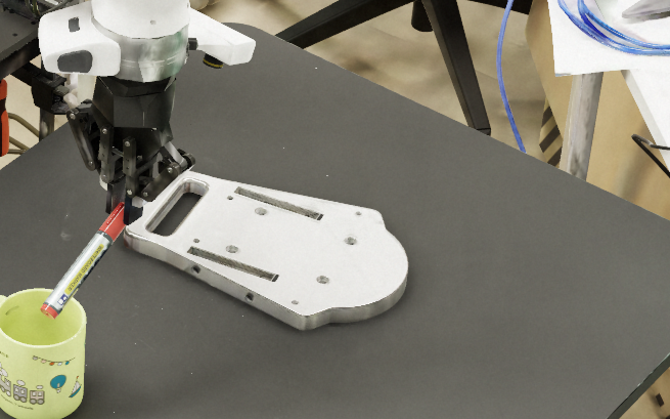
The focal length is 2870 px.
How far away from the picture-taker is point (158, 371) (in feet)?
9.066

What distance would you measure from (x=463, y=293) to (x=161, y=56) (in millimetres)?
525

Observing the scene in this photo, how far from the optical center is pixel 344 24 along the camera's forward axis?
4352mm

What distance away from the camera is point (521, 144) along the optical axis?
3.544 metres

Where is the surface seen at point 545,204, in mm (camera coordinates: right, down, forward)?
(222, -5, 3018)

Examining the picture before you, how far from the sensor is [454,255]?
115.69 inches

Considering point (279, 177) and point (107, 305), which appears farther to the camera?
point (279, 177)

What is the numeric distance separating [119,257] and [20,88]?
60.67 inches

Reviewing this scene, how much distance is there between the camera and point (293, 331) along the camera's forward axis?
282.5cm

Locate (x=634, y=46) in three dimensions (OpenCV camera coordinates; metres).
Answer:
(0.345, -0.187, 3.302)

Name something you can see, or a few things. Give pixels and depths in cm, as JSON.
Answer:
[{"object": "silver metal plate", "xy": [311, 261], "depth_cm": 288.1}, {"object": "marker", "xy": [57, 299], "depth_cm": 261.4}, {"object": "yellow green cup", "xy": [52, 382], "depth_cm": 266.3}]

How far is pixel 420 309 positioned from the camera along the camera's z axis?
286.6 centimetres

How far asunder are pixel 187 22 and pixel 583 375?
57.7 cm

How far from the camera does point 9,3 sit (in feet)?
10.003

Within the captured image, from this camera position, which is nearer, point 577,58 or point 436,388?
point 436,388

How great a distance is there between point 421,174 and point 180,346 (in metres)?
0.387

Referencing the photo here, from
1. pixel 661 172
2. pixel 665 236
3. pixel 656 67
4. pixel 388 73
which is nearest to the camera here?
pixel 665 236

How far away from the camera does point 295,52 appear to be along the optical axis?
3201 millimetres
